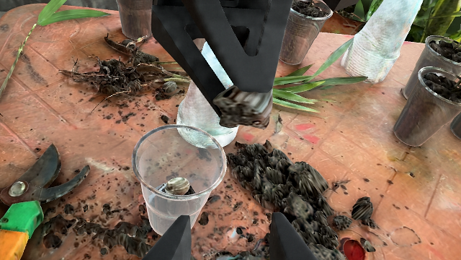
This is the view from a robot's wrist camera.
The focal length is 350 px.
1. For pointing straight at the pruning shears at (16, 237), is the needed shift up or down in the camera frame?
down
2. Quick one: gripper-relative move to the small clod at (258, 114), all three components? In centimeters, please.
1.0 cm right, 1.4 cm up, 5.2 cm forward
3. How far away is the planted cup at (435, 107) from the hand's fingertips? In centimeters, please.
39.5 cm
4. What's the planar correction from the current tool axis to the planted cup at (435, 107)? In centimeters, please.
23.4 cm right, 10.1 cm down
